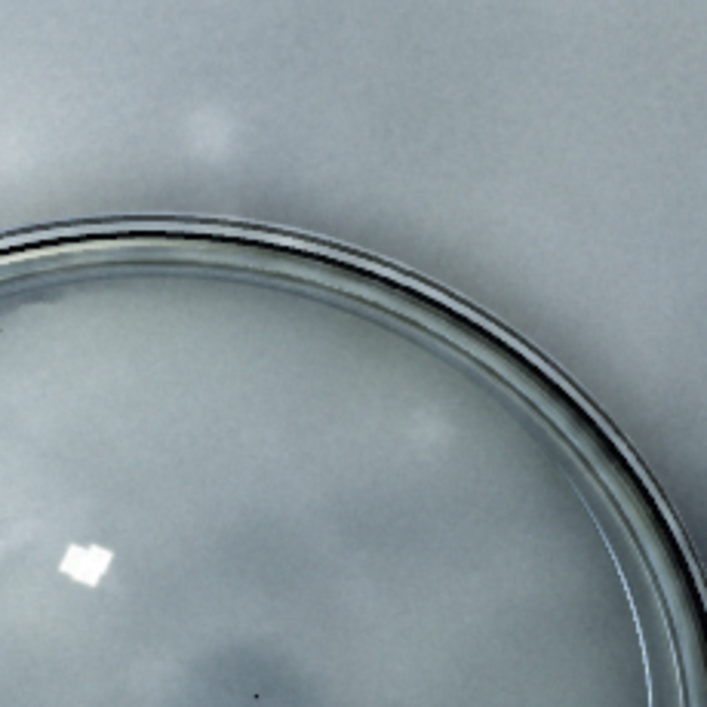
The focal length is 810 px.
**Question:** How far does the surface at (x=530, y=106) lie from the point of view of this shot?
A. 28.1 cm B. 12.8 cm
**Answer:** B

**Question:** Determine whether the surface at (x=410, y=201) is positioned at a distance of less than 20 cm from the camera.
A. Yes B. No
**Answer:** A

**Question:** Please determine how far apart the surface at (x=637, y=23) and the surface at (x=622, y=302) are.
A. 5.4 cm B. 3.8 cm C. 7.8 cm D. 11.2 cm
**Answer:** B

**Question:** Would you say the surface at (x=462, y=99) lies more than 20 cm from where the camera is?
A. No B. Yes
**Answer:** A

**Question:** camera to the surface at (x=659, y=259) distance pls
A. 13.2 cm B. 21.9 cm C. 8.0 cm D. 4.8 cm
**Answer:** A

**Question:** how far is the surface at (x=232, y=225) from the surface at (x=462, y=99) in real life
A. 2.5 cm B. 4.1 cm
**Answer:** B

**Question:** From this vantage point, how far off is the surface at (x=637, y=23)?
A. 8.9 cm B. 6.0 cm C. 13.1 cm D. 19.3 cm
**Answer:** C

